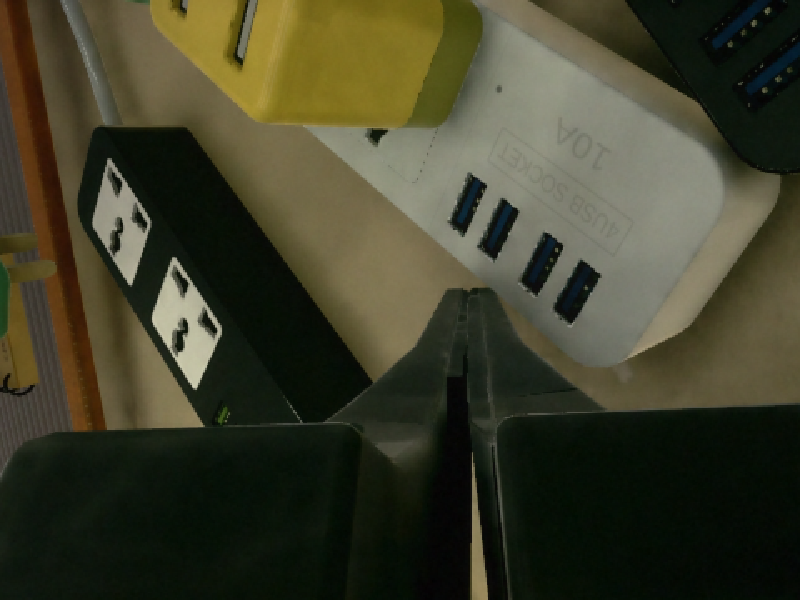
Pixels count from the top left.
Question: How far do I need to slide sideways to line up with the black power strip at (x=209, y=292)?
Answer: left: 3 inches

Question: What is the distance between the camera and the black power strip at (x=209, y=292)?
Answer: 9 inches

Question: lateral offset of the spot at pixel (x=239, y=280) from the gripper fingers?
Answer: left: 3 inches

